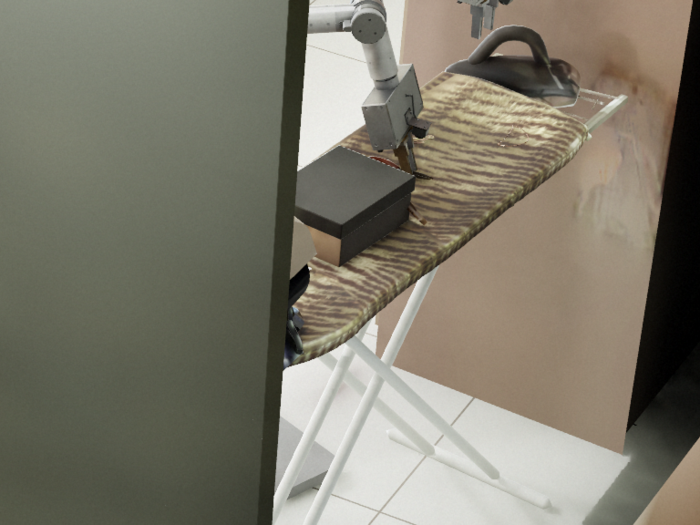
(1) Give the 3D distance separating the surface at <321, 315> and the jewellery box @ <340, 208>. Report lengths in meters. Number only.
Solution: 0.21
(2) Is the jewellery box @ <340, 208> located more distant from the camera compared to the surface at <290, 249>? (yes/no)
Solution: Yes
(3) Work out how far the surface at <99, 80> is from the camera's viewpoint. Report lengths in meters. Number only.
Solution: 3.51
